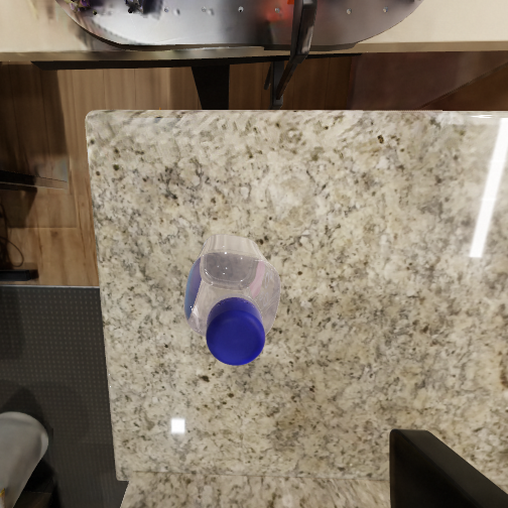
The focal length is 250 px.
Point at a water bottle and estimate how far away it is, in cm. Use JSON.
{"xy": [250, 271], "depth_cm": 15.7}
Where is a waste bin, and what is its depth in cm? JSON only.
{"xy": [22, 447], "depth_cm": 121.7}
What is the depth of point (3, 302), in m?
1.250
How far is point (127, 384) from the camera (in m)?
0.336
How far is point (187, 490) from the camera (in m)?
0.342
